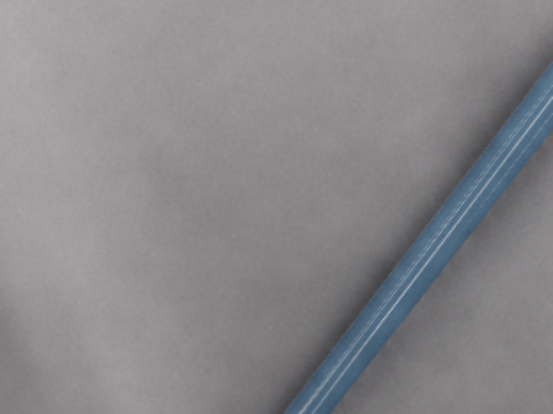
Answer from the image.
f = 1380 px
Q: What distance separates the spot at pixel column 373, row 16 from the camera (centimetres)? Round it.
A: around 15 centimetres
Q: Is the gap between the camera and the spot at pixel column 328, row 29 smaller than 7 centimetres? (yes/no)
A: no
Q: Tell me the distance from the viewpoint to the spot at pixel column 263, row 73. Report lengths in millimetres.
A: around 156 millimetres
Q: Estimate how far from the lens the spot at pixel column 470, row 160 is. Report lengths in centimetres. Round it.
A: around 16 centimetres
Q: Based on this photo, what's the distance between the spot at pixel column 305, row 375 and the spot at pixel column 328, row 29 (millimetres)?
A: around 45 millimetres
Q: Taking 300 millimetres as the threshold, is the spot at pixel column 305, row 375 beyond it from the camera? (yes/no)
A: no
